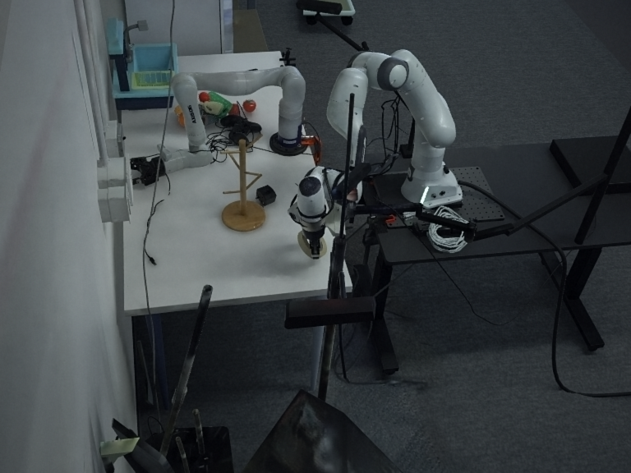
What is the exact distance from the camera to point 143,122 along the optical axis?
10.257 feet

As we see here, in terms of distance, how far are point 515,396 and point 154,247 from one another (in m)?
1.631

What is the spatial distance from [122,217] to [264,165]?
2.676ft

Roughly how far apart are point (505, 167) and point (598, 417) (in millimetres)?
1106

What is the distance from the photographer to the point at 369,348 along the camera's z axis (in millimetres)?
3253

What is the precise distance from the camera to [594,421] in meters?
3.046

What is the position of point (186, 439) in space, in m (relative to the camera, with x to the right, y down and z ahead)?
(-0.423, 0.665, 2.418)

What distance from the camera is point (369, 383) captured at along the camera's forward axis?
311.9 cm

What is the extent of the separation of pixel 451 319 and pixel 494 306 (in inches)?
9.05

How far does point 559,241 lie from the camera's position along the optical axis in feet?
8.914

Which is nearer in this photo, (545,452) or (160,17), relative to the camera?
(545,452)

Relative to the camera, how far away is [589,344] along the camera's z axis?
3.237 m

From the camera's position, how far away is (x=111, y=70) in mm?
3528

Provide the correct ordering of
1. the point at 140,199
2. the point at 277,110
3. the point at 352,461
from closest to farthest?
the point at 352,461 < the point at 140,199 < the point at 277,110

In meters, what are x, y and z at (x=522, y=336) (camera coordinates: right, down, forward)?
(0.937, 0.453, 3.352)

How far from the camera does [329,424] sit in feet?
6.316
